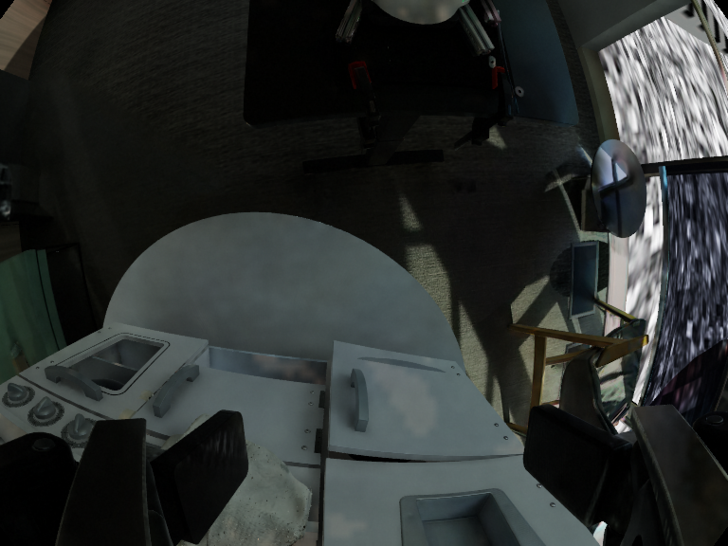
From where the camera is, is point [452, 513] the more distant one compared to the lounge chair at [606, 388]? no
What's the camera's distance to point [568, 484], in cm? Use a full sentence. Looking through the camera, point [568, 484] is about 5.1 centimetres away.
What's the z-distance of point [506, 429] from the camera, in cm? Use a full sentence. Measured from the camera, point [506, 429] is 35.3 centimetres away.
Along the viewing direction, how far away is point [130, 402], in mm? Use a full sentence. In this image, the depth of point [130, 402] is roughly 294 millimetres.
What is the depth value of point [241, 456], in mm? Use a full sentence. Seen from the camera, point [241, 456] lies at a depth of 72 millimetres.
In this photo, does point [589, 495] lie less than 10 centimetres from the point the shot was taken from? yes
